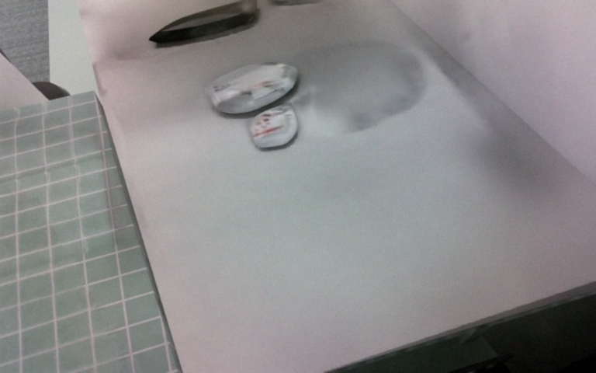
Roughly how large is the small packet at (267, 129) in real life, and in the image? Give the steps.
Real size: about 8.4 cm
Opposite edges: (251, 135), (296, 120)
Size in the image = sqrt((296 - 251)^2 + (135 - 120)^2) = 47 px
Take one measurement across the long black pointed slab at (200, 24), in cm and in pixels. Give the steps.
Real size: about 22.5 cm
Opposite edges: (149, 38), (256, 9)
Size in the image = sqrt((256 - 149)^2 + (38 - 9)^2) = 111 px
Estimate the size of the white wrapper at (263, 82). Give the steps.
Real size: about 17.3 cm
Opposite edges: (211, 103), (296, 69)
Size in the image = sqrt((296 - 211)^2 + (103 - 69)^2) = 92 px
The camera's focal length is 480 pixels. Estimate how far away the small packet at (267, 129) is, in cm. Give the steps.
Depth = focal length * real size / size in the image = 480 * 8.4 / 47 = 85.8 cm
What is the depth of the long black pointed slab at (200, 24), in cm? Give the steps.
Depth = focal length * real size / size in the image = 480 * 22.5 / 111 = 97.3 cm
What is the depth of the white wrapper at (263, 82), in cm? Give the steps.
Depth = focal length * real size / size in the image = 480 * 17.3 / 92 = 90.3 cm
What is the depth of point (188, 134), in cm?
85.4
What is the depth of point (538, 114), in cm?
82.9
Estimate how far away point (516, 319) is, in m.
1.191
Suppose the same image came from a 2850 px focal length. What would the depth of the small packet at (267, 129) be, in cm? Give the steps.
Depth = focal length * real size / size in the image = 2850 * 8.4 / 47 = 509.4 cm
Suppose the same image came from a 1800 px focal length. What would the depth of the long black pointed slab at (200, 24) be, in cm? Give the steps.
Depth = focal length * real size / size in the image = 1800 * 22.5 / 111 = 364.9 cm
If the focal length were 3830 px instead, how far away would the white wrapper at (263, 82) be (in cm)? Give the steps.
Depth = focal length * real size / size in the image = 3830 * 17.3 / 92 = 720.2 cm
